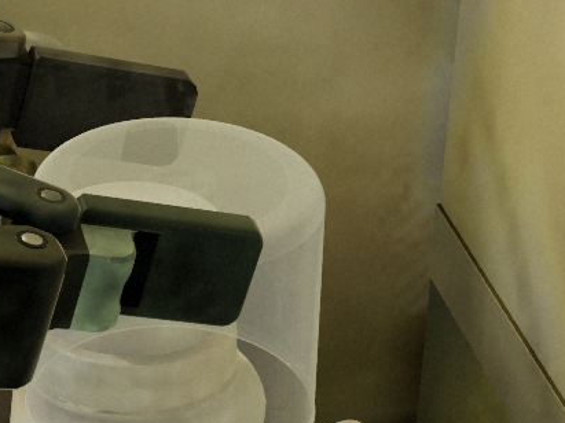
need distance the point at (415, 166) to the point at (461, 188)
(a) 4 centimeters
(b) 3 centimeters
Answer:
a
What's the spatial distance between the point at (418, 73) and the point at (457, 349)?
(a) 9 centimeters
(b) 32 centimeters
(c) 17 centimeters
(d) 60 centimeters
Answer:
c
Tell me the distance between the point at (349, 235) and the point at (517, 41).
(a) 39 centimeters
(b) 11 centimeters
(c) 20 centimeters
(d) 6 centimeters
Answer:
c
How far off is the point at (517, 41) from whoever took this picture?
(a) 53 centimeters
(b) 111 centimeters
Answer:
b
From the viewpoint of this shot, is the point at (415, 166) under 200 centimeters away?
(a) Yes
(b) No
Answer:
a
Check: the point at (457, 349) nearer than 290 centimeters to camera?
(a) No
(b) Yes
Answer:
b
Need depth of the point at (349, 235) from the camera.
(a) 566 centimeters
(b) 126 centimeters
(c) 59 centimeters
(d) 267 centimeters
Answer:
b
Looking at this photo, what's the depth of the point at (300, 21)?
(a) 119 centimeters
(b) 19 centimeters
(c) 35 centimeters
(d) 64 centimeters
Answer:
a
